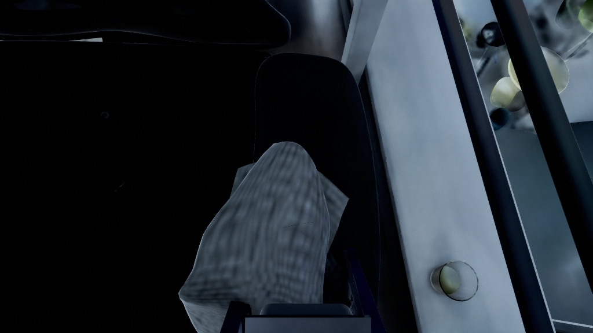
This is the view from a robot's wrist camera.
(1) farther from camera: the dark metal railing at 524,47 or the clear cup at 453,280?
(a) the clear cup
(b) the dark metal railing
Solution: a
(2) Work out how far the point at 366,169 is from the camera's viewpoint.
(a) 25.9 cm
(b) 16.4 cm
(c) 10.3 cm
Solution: a
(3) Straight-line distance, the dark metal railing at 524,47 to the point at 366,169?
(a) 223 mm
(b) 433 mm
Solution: b
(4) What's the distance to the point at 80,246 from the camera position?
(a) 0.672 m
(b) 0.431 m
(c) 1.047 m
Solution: b
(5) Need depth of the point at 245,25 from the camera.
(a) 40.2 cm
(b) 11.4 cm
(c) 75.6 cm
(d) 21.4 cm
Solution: a
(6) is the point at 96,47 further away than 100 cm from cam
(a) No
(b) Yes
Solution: a
